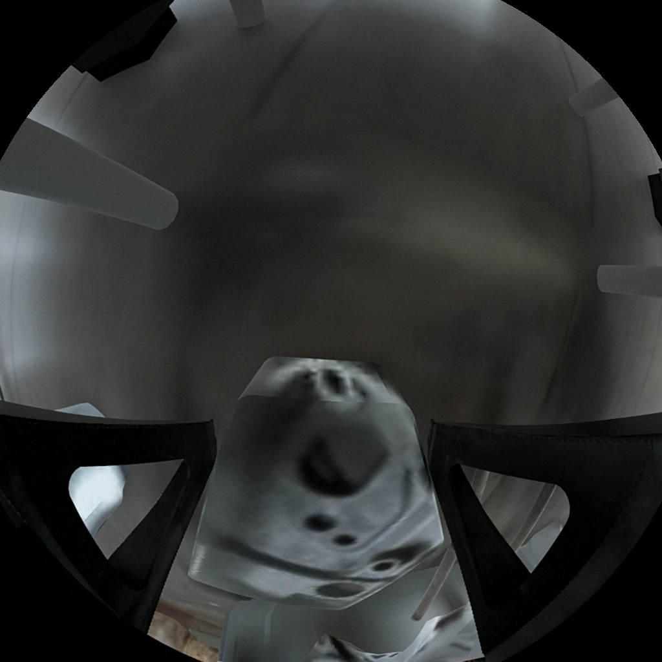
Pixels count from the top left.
Is the grey metal casting at pixel (294,489) out past 3 inches from the camera?
no
What is the range offset of point (452,589) behind point (306,507)?
1.3 inches
What's the distance to point (516,429) from the camera position?
1.5 inches
Given point (373,595) and point (99,469), return the one farther from the camera.
point (373,595)
Give me the direct distance from point (99,469) to the grey metal casting at pixel (294,489).
4.0 inches
